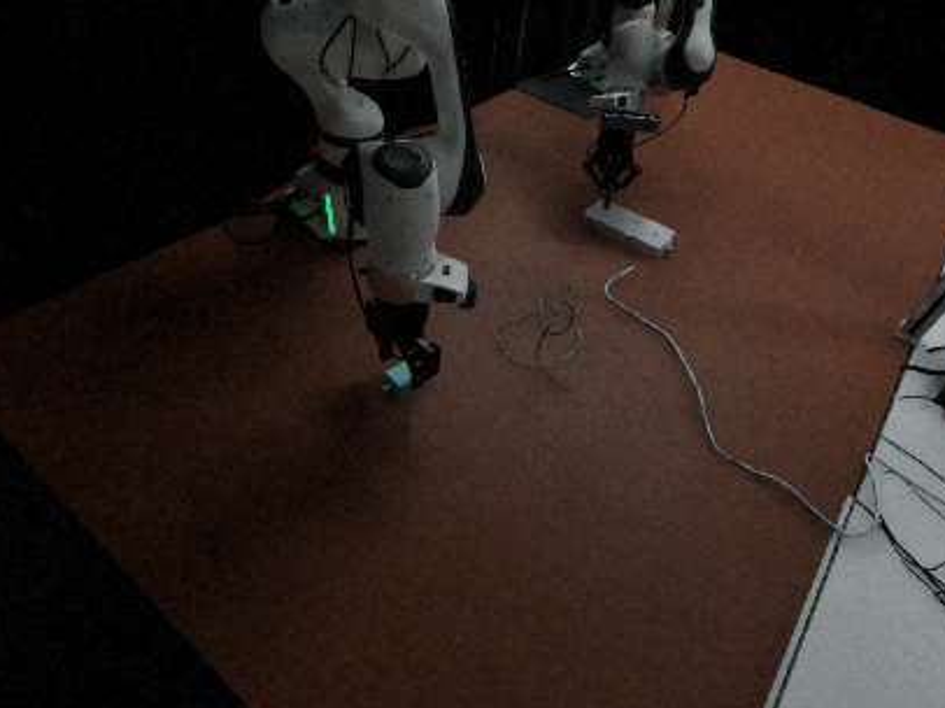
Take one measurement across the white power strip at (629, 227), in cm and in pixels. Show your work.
True size ≈ 20.2 cm
Edges: (589, 207), (672, 249)
Size in pixels = √((672 - 589)² + (249 - 207)²) = 93 px
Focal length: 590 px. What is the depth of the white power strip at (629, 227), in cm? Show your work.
Depth = focal length · true size / size in pixels = 590 · 20.2 / 93 = 128.2 cm
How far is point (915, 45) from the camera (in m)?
1.820
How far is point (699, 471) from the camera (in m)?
0.883
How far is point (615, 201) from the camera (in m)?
1.363
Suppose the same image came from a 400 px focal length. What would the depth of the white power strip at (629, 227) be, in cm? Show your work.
Depth = focal length · true size / size in pixels = 400 · 20.2 / 93 = 86.9 cm
